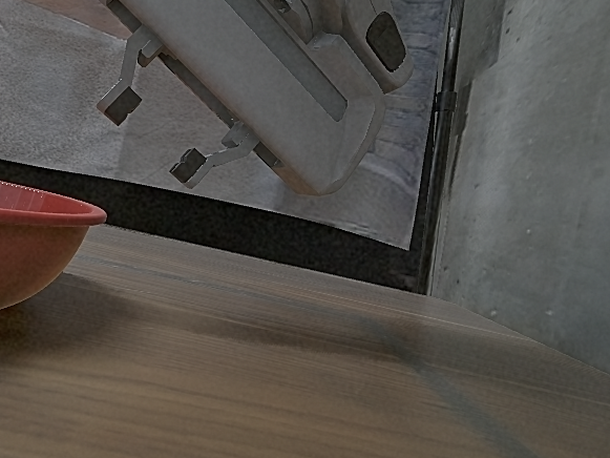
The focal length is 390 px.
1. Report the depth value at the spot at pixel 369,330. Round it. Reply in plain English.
Around 0.35 m.
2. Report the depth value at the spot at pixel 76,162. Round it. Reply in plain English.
Around 0.50 m.
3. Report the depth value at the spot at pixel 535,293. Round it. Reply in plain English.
Around 0.53 m.
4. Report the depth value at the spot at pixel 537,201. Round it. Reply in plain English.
Around 0.56 m.
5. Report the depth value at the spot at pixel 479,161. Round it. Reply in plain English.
Around 0.69 m.
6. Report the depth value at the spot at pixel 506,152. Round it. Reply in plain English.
Around 0.63 m.
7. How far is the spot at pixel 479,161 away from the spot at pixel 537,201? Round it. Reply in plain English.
About 0.15 m, straight-line.
